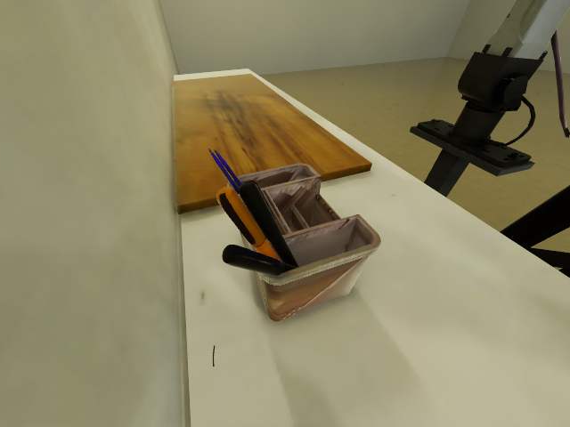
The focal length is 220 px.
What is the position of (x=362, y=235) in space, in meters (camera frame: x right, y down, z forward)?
(0.066, 0.019, 0.194)

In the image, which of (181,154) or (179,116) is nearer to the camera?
(181,154)

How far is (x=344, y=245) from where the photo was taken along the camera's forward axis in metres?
0.218

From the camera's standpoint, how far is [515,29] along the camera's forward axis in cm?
34.5

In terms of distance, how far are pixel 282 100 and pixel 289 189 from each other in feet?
1.870

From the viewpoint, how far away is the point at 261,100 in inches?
27.00

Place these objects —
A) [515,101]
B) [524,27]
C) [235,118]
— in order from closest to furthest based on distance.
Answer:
1. [524,27]
2. [515,101]
3. [235,118]

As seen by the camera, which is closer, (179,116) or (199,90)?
(179,116)

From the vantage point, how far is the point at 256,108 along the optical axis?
2.057ft

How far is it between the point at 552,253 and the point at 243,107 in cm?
94.5

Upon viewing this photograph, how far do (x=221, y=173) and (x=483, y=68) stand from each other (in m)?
0.472

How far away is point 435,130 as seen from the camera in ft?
1.650

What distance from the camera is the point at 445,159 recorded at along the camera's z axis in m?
0.504

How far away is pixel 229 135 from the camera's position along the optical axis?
0.483 meters

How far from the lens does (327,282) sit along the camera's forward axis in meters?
0.187

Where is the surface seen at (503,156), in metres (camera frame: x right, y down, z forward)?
(0.389, -0.103, 0.418)

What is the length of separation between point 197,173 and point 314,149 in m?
0.233
